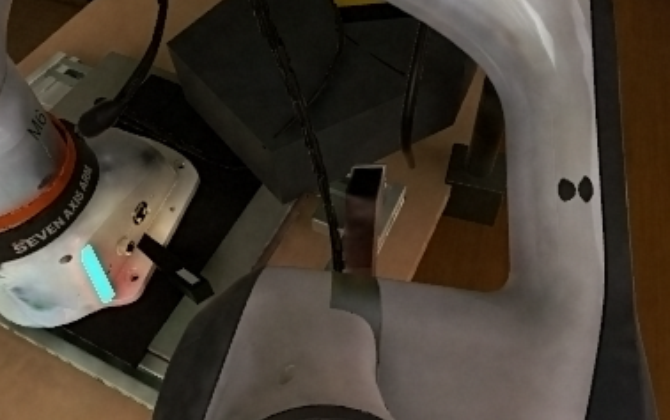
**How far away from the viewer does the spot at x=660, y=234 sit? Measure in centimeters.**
145.3

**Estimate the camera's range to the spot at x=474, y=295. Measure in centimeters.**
24.3

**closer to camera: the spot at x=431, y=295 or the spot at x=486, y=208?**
spot at x=431, y=295

